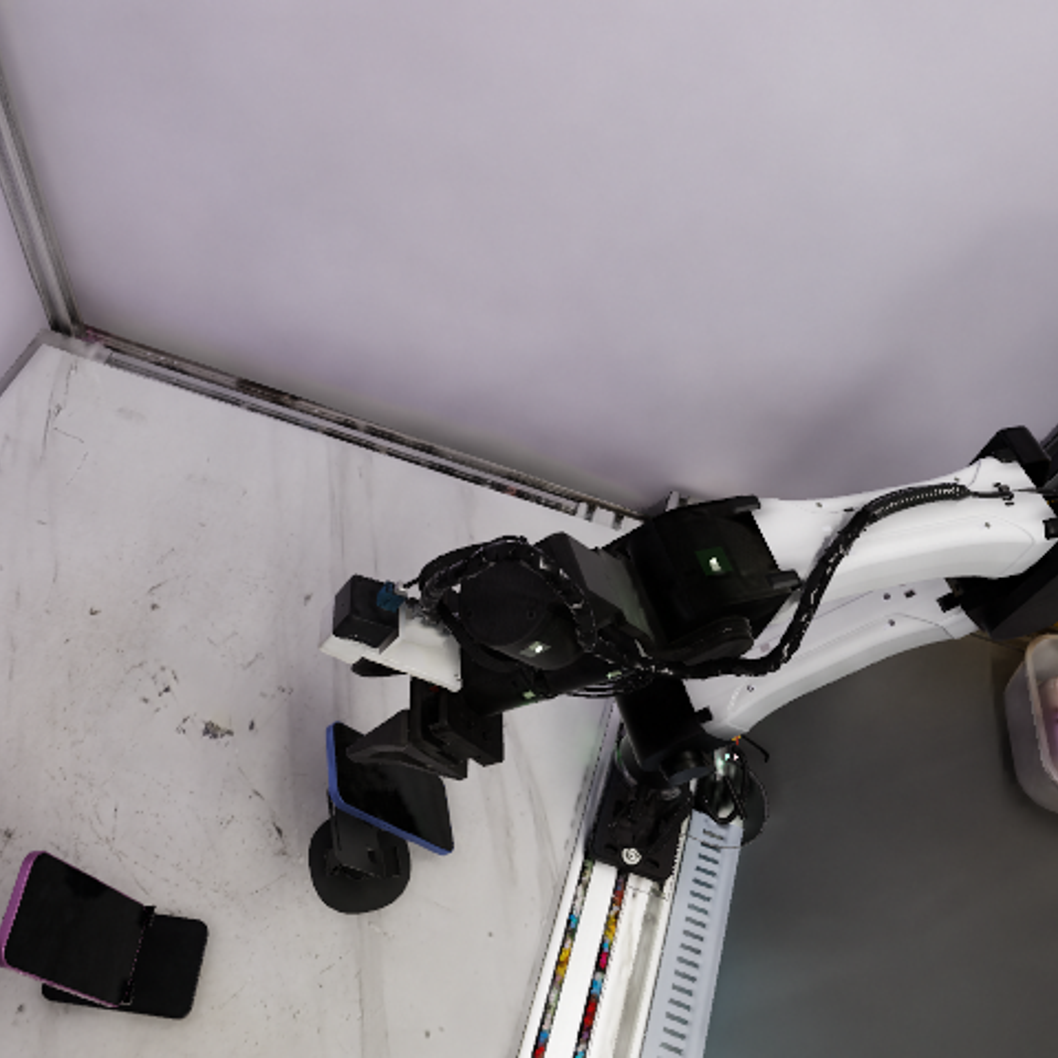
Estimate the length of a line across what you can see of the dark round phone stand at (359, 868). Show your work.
Physical size ≈ 8.8 cm
Edges: (311, 837), (400, 895)
Size in the image = √((400 − 311)² + (895 − 837)²) = 106 px
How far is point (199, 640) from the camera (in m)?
0.930
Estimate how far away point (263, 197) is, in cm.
91.2
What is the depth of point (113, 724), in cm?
88.1
